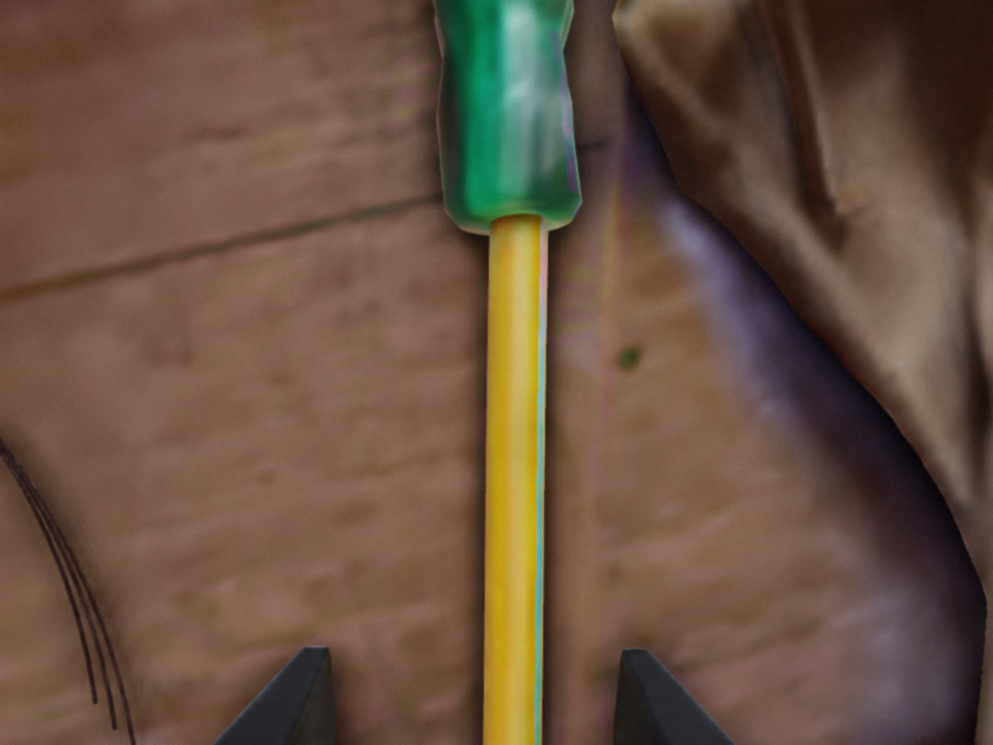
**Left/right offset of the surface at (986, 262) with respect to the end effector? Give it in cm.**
right by 6.0

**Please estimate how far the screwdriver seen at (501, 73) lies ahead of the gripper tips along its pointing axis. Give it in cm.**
3.4

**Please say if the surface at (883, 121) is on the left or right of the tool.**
right

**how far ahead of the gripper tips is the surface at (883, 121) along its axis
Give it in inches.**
1.4

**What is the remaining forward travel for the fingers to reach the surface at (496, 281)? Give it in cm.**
2.4

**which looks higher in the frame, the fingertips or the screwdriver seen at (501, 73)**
The screwdriver seen at (501, 73).

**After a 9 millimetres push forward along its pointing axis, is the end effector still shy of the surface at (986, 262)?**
Yes.

